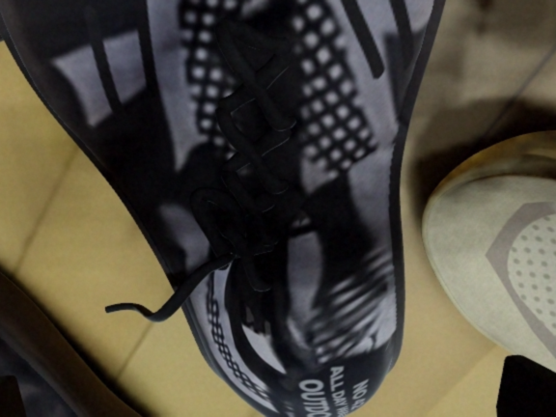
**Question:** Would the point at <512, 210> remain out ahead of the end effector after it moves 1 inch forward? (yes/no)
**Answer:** Yes

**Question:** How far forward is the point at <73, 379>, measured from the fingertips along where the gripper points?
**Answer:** Approx. 4.3 inches

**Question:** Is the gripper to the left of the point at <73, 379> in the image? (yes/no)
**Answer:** No

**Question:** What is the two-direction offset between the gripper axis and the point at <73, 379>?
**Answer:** 3.0 inches left, 3.6 inches down

